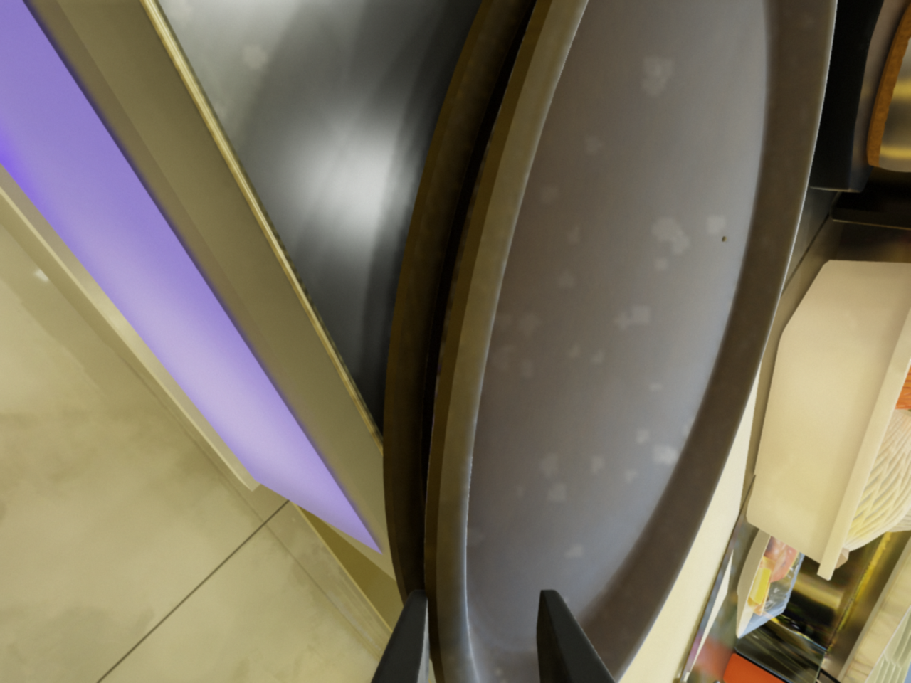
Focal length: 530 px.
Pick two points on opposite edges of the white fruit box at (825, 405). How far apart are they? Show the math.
Actual size: about 35.9 cm
Edge pixels: (776, 538), (879, 261)
Apparent size = sqrt((879 - 776)^2 + (538 - 261)^2) = 296 px
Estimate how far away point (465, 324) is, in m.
0.08
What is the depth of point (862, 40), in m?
0.34
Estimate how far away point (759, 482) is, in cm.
66.7
